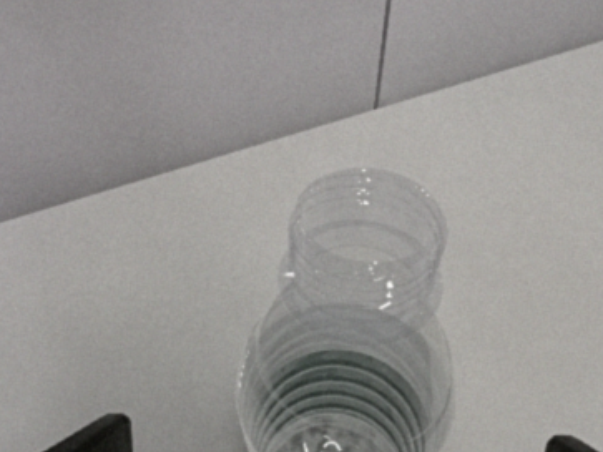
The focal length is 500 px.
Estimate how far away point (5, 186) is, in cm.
33.1
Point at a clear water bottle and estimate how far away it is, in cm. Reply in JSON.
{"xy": [334, 449], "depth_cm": 11.2}
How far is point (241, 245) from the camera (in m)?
0.32
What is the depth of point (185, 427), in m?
0.24
